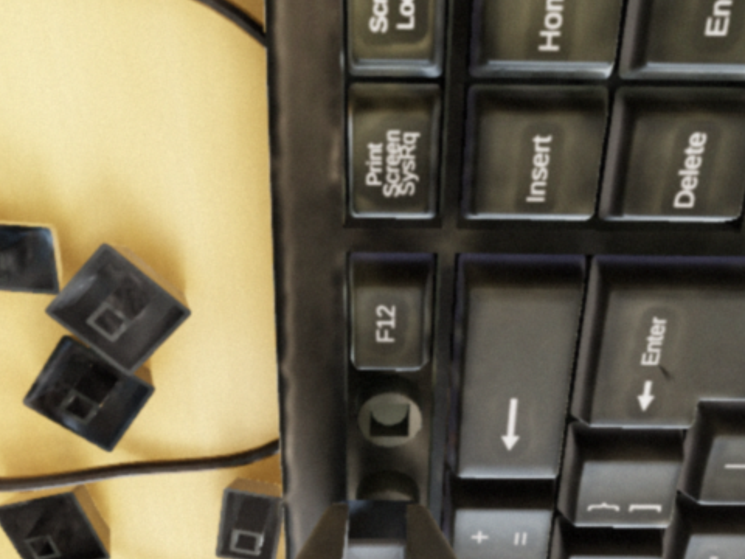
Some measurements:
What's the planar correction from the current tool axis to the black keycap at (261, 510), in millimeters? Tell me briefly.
Shift 23 mm to the left and 14 mm down.
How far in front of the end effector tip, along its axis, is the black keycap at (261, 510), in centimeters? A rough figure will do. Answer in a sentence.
Only counting the approach direction, the black keycap at (261, 510) is forward of the fingertip plane by 2 cm.
